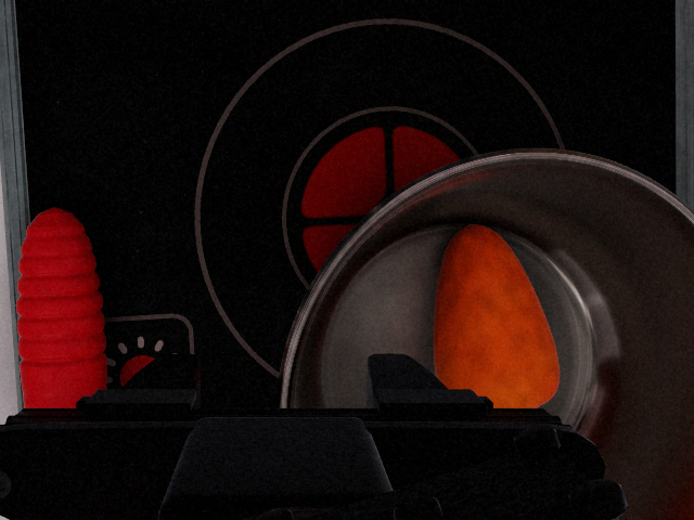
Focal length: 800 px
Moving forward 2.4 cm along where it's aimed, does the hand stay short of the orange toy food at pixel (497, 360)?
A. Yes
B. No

B

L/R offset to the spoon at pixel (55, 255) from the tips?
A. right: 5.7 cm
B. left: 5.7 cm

B

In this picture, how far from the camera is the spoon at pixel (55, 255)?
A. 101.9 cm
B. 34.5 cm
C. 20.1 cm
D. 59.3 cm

C

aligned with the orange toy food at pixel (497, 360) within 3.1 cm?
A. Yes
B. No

B

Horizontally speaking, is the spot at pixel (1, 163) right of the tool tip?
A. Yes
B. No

B

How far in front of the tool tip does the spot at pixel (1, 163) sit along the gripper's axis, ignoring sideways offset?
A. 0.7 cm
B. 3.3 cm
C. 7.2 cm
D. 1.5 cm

B

